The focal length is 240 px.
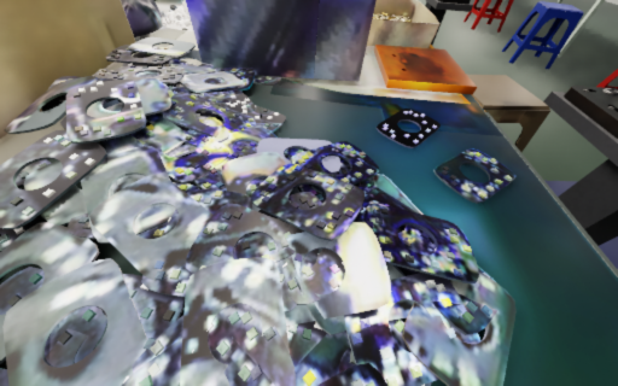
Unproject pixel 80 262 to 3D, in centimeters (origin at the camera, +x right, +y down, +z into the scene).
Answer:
(-11.1, 3.4, 11.6)

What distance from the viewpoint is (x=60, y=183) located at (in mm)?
130

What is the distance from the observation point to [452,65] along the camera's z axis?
1.020 ft

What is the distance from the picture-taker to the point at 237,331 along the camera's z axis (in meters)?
0.100

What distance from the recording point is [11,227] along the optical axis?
0.116 m

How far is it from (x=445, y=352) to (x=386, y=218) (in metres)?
0.067

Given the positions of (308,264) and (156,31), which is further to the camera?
(156,31)

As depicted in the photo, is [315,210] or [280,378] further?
[315,210]

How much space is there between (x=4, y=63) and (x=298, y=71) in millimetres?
242

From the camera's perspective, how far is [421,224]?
0.463 feet

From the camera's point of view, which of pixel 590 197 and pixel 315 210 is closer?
pixel 315 210

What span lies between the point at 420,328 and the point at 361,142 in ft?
0.482

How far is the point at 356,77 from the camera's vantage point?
0.277m

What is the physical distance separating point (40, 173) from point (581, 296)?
0.309 meters

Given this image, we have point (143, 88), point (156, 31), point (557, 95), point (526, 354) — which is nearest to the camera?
point (526, 354)

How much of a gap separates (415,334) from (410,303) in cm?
1.4

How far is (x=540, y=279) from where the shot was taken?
0.137m

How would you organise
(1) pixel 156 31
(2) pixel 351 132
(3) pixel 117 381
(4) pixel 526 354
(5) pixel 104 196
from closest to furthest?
(3) pixel 117 381 < (4) pixel 526 354 < (5) pixel 104 196 < (2) pixel 351 132 < (1) pixel 156 31

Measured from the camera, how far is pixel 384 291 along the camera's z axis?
0.356 ft

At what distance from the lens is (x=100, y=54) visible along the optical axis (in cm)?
26.6

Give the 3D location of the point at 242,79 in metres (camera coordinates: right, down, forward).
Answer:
(-0.071, -0.121, 0.254)

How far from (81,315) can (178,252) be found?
44mm

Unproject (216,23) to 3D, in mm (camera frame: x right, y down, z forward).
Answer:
(-92, -169, 238)
